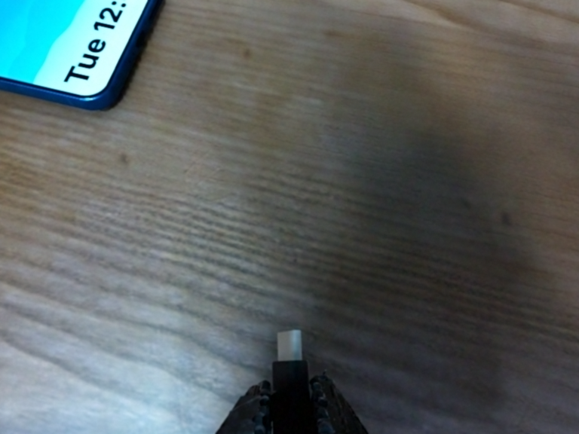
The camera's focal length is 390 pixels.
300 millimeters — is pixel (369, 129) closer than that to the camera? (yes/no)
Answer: yes
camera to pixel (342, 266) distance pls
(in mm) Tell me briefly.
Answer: From the lens, pixel (342, 266) is about 139 millimeters away.
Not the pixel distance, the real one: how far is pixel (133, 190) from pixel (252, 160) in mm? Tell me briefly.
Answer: The vector from pixel (133, 190) to pixel (252, 160) has a length of 47 millimeters.
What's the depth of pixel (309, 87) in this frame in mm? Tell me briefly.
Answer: Measured from the camera, pixel (309, 87) is 164 millimeters away.
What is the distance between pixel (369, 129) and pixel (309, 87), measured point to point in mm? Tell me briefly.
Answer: The estimated distance from pixel (309, 87) to pixel (369, 129) is 32 millimeters.
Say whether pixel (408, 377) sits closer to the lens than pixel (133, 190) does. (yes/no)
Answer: yes
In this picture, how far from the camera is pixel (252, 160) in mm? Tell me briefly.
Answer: From the viewpoint of this photo, pixel (252, 160) is 153 millimeters away.
